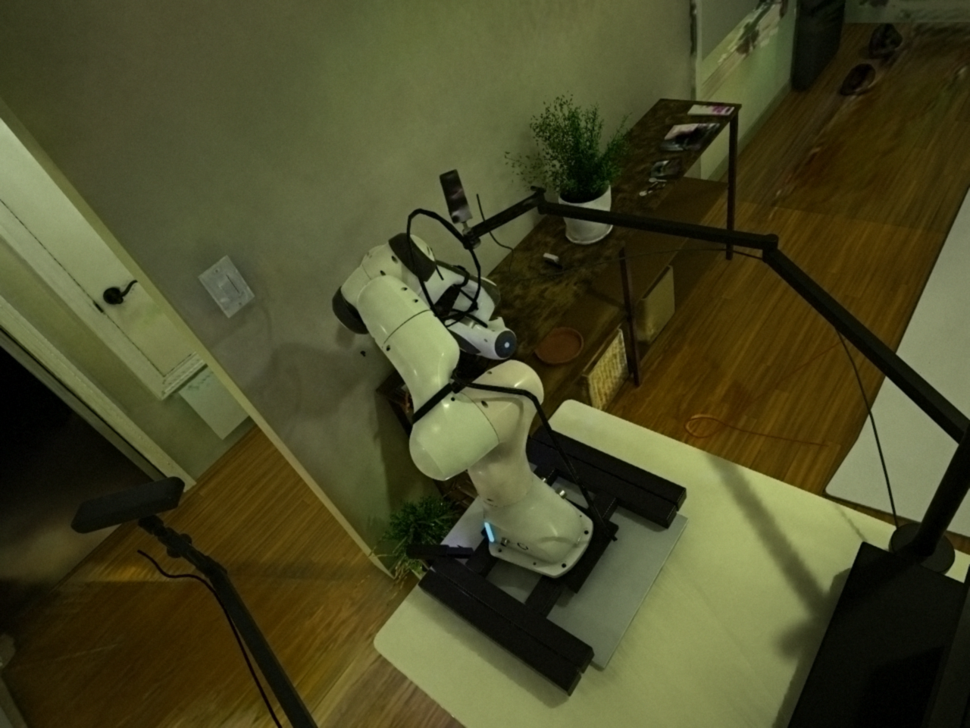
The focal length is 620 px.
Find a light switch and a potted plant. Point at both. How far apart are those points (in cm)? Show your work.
Light switch: pixel (220, 277), depth: about 137.3 cm
Potted plant: pixel (599, 198), depth: about 196.1 cm
Offset in the image plane: about 100.5 cm
Depth offset = 196.1 - 137.3 = 58.8 cm
Total distance = sqrt(offset in the image plane^2 + depth offset^2) = sqrt(100.5^2 + 58.8^2) = 116.4 cm
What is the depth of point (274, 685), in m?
0.80
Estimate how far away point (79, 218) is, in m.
2.17
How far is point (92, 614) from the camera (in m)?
2.50
